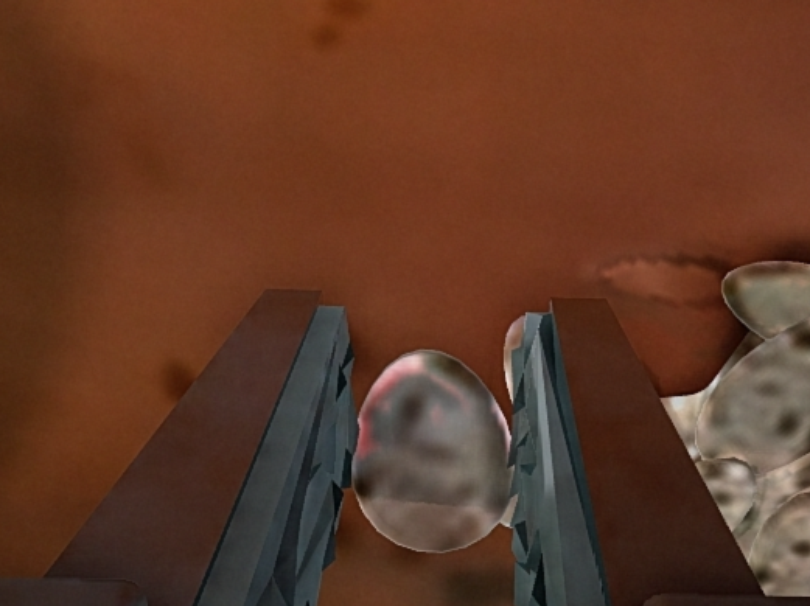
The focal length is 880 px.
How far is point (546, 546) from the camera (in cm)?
4.5
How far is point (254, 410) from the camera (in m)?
0.05
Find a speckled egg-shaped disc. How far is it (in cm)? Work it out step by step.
Location: (423, 403)
Endpoints: (428, 551), (439, 351)
Size in pixels = sqrt((439 - 428)^2 + (551 - 351)^2) = 200 px
Physical size: about 1.7 cm
Distance = focal length * physical size / size in pixels = 880 * 1.7 / 200 = 7.5 cm
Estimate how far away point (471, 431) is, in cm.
7.2
